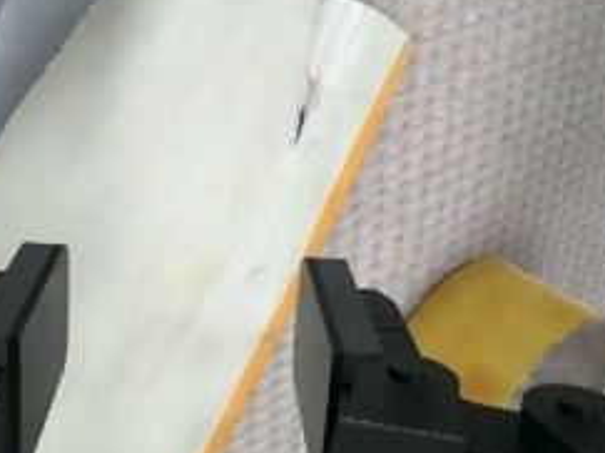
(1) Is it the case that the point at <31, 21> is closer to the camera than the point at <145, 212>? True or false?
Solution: true
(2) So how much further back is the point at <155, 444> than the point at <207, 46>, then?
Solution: 64 mm
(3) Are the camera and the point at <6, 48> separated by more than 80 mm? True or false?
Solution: true
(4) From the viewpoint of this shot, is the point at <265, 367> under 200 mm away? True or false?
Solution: false
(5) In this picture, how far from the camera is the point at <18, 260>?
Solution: 140 mm
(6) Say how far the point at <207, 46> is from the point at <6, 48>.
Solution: 54 mm
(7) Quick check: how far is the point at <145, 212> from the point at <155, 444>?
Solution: 86 mm
